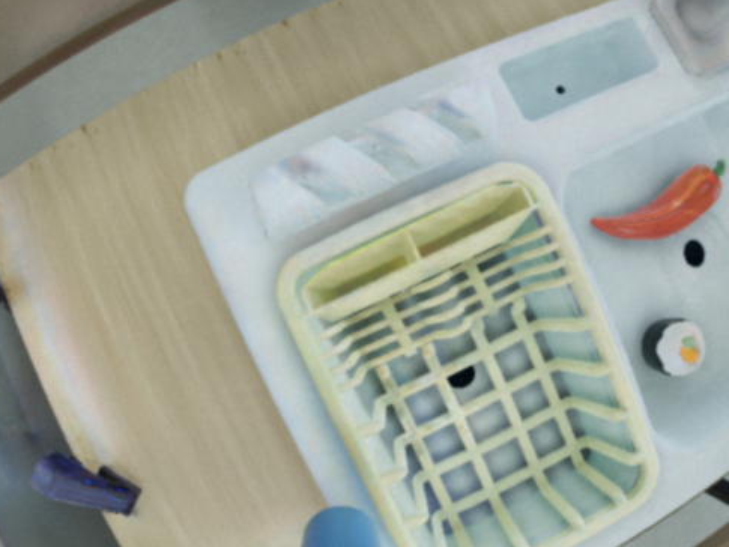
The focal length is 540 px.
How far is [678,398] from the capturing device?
0.292m

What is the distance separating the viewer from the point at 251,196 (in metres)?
0.226

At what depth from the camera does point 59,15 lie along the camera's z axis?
0.811ft

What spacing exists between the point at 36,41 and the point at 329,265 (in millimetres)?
213

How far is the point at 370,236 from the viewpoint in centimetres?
23.3

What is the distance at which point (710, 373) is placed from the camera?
0.296m

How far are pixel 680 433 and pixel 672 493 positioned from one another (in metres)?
0.037

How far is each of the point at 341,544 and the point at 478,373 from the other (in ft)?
0.488

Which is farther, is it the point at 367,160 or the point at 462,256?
the point at 462,256

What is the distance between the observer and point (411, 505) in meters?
0.272

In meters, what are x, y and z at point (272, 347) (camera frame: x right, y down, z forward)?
(-0.041, 0.033, 0.237)

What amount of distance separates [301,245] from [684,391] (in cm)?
25.2

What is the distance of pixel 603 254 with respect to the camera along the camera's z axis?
30.0cm

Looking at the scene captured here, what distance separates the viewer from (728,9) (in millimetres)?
208

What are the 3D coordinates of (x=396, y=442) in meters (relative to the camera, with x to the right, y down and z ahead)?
(0.017, 0.088, 0.271)

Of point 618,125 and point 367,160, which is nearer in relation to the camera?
point 367,160
